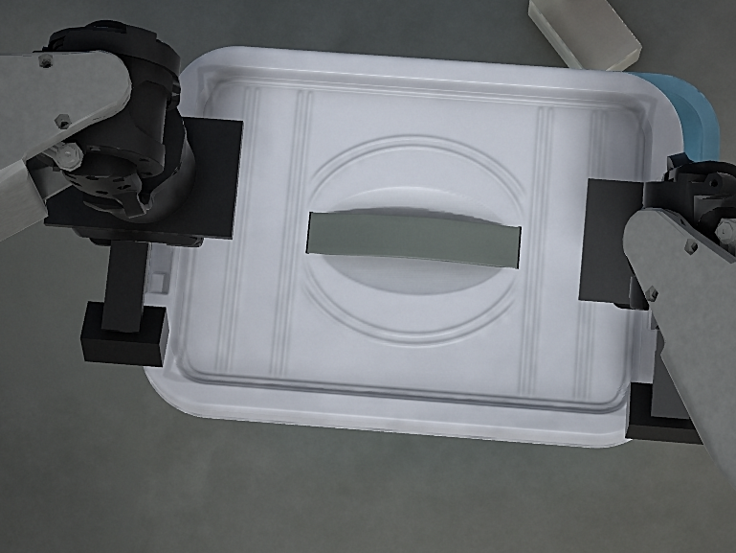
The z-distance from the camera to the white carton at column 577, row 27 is 137.6 centimetres.
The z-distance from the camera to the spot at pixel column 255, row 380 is 115.7 centimetres.
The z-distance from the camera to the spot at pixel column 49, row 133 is 91.5 centimetres.
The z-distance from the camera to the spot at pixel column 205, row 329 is 116.7 centimetres.
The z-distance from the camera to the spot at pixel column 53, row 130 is 91.6 centimetres.
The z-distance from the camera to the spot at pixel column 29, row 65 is 92.1 centimetres.
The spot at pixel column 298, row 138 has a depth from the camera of 119.3 centimetres.
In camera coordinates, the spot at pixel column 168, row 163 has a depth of 101.6 centimetres.
